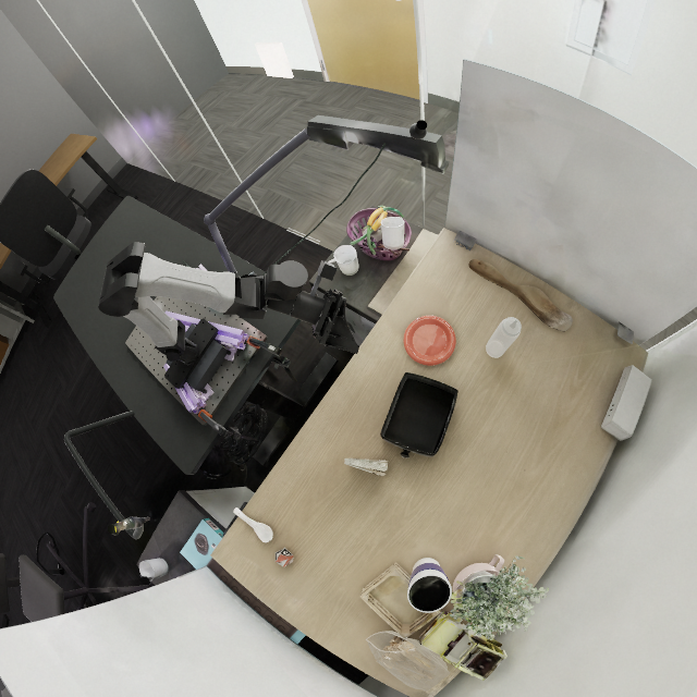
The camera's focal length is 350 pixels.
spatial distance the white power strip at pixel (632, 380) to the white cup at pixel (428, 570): 68.8 cm
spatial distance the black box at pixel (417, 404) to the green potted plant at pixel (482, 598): 49.3 cm
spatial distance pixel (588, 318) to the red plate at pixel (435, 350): 46.8 cm
